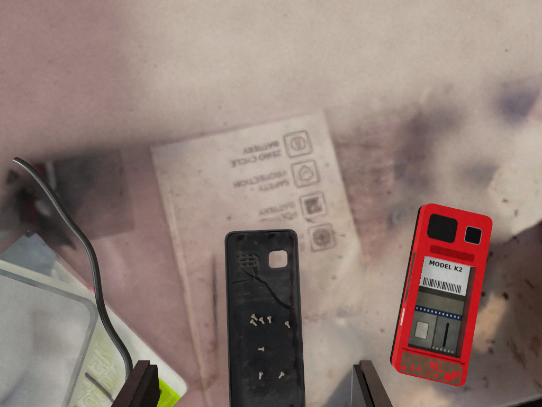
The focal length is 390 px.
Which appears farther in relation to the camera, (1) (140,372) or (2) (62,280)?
(2) (62,280)

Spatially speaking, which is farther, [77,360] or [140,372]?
[77,360]

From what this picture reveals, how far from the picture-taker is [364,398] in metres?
0.120

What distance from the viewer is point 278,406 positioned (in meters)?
0.256

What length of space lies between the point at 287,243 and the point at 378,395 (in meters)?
0.150

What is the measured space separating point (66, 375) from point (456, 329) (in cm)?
25.2

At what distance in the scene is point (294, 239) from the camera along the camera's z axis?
10.48 inches

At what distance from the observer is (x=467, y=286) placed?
261mm

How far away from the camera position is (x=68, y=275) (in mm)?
255

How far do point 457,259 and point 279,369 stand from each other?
5.48 inches

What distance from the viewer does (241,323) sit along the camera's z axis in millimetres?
260

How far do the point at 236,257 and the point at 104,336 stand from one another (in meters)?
0.099

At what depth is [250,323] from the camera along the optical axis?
0.260 m

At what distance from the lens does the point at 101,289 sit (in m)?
0.253

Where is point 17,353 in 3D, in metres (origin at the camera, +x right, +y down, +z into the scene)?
(-0.157, 0.092, 0.239)

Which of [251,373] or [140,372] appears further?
[251,373]

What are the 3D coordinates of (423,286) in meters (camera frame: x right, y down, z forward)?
(0.103, 0.056, 0.261)
